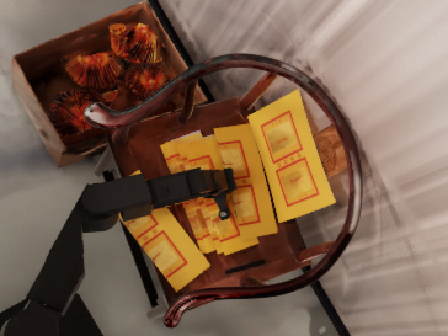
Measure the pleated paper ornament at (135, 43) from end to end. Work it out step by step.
True span ≈ 14.9 cm
Edges: (111, 43), (160, 43)
Apparent span = 160 - 111 = 49 px
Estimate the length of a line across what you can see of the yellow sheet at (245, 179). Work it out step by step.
True span ≈ 33.4 cm
Edges: (233, 128), (260, 236)
Apparent span = √((260 - 233)² + (236 - 128)²) = 111 px
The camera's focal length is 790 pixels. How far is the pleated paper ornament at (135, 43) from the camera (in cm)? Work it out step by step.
Depth = focal length · true span / apparent span = 790 · 14.9 / 49 = 240.2 cm
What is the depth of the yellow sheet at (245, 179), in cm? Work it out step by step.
Depth = focal length · true span / apparent span = 790 · 33.4 / 111 = 237.7 cm
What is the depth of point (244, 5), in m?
2.252
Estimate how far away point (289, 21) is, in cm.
208.6
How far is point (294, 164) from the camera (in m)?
2.293
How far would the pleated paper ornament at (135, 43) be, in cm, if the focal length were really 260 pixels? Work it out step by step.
Depth = focal length · true span / apparent span = 260 · 14.9 / 49 = 79.1 cm
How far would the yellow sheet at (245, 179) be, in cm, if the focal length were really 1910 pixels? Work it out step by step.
Depth = focal length · true span / apparent span = 1910 · 33.4 / 111 = 574.7 cm
